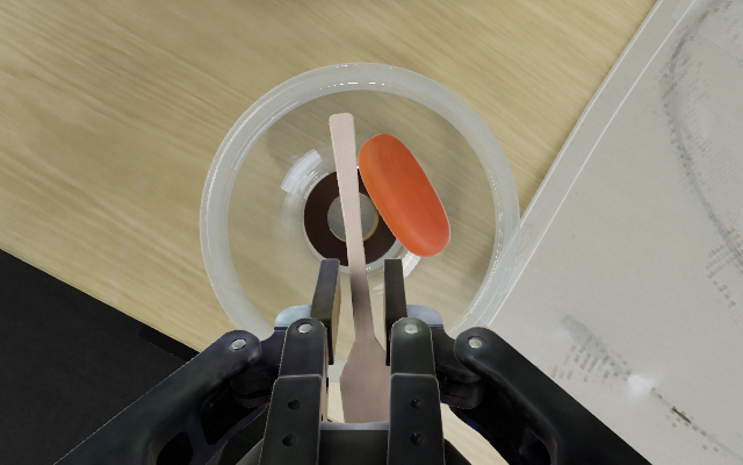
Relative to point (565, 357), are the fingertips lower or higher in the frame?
higher
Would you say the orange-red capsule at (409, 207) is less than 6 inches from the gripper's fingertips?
yes
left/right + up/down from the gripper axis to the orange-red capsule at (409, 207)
1.1 inches right and 0.5 inches down
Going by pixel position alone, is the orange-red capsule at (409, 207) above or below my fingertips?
above
